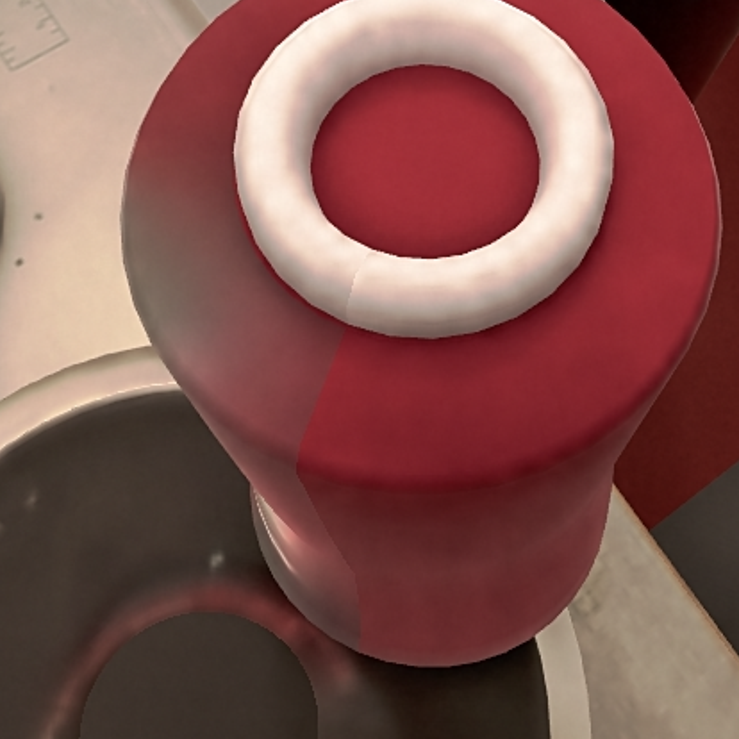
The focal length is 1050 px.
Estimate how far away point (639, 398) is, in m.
0.07
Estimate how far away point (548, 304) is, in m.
0.06
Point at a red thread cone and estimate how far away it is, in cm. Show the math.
Pixel: (356, 140)
Endpoints: (199, 414), (710, 147)
Apparent size = √((710 - 199)² + (414 - 147)²) = 577 px
Physical size ≈ 3.8 cm
Distance from the camera = focal length × physical size / apparent size = 1050 × 3.8 / 577 = 6.9 cm
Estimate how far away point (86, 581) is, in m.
0.16
